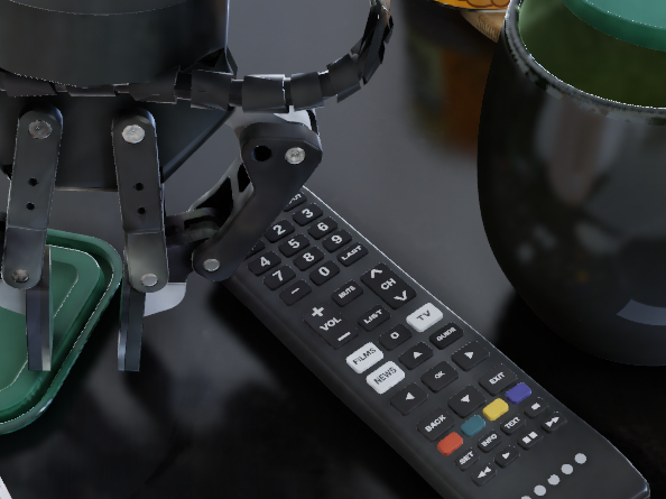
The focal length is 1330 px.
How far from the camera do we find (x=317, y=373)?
1.361 ft

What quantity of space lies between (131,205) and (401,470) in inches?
4.44

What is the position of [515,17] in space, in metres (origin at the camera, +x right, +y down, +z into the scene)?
(0.051, -0.065, 0.372)

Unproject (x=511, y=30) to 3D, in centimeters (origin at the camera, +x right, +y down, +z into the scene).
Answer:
(5.0, -6.1, 36.7)

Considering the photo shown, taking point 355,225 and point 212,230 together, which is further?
point 355,225

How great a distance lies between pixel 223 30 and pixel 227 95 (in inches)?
1.20

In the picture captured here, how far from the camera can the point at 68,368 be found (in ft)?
1.42

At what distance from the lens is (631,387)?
412 millimetres

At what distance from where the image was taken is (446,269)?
17.94 inches

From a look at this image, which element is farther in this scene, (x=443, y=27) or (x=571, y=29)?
(x=443, y=27)

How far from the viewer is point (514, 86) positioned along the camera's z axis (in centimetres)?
36.4

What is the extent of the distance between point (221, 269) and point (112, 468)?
0.230 ft

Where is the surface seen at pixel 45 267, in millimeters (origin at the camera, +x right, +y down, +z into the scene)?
(-89, 6, 412)

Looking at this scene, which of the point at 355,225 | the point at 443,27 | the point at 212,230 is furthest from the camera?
the point at 443,27

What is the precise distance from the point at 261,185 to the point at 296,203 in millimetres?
68

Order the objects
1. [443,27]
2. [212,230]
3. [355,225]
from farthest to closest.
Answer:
[443,27], [355,225], [212,230]

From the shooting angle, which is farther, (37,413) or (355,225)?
(355,225)

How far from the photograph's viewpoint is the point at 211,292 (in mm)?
459

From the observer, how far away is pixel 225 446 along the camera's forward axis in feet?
1.35

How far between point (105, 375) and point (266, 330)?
0.180ft

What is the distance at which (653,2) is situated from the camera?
367 millimetres

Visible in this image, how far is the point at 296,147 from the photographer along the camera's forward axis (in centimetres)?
37.8

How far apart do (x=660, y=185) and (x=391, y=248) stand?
0.449ft
